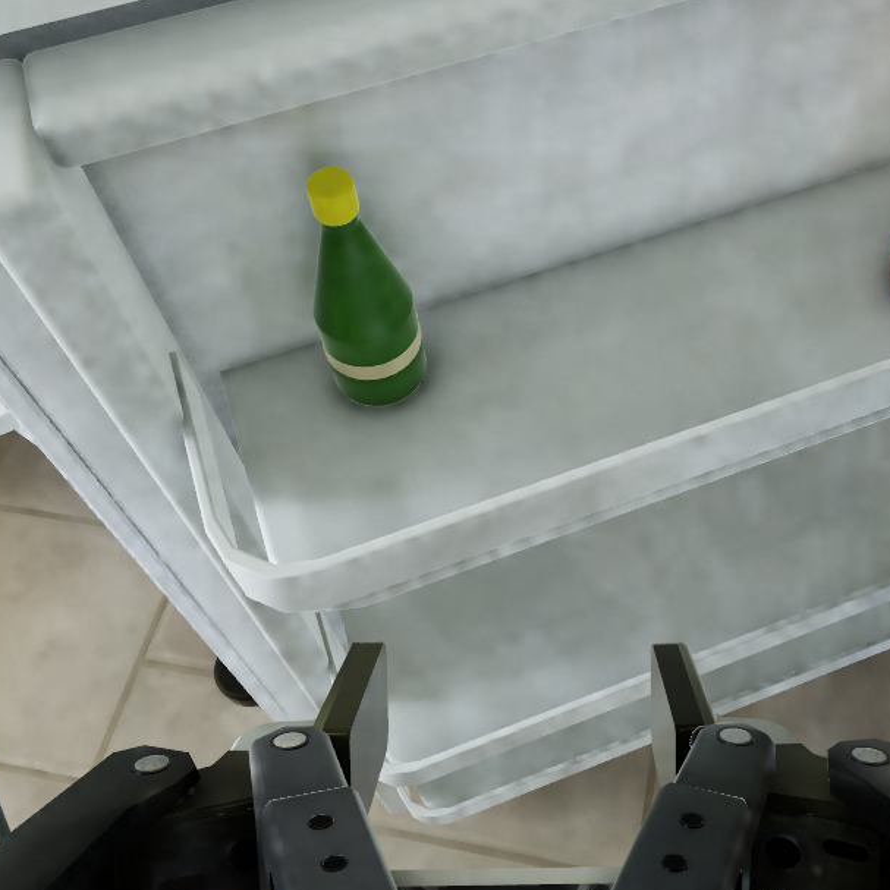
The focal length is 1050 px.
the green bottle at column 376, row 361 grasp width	38 mm
